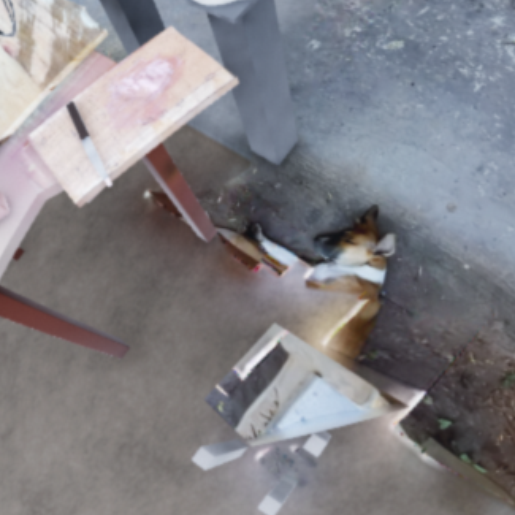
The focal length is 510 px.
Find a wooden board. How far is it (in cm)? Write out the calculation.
Position in the image: (113, 133)
Opposite edges: (92, 140), (205, 52)
Size in pixels = sqrt((205 - 92)**2 + (140 - 52)**2) = 143 px
Real size ~ 26.2 cm
Depth = focal length * real size / size in pixels = 510 * 26.2 / 143 = 93.4 cm
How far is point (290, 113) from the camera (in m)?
1.554
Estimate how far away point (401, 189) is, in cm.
160.8
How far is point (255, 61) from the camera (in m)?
1.210
